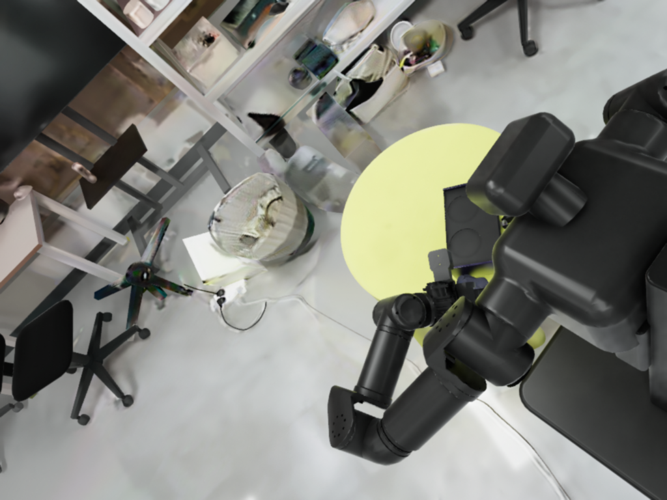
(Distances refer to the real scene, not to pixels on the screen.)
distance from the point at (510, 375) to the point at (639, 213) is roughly 11 inches
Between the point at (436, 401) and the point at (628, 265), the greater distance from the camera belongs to the point at (436, 401).
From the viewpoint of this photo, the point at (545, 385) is 60 inches away.
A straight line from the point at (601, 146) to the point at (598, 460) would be 41 inches long.
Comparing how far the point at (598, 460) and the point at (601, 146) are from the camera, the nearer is the point at (601, 146).
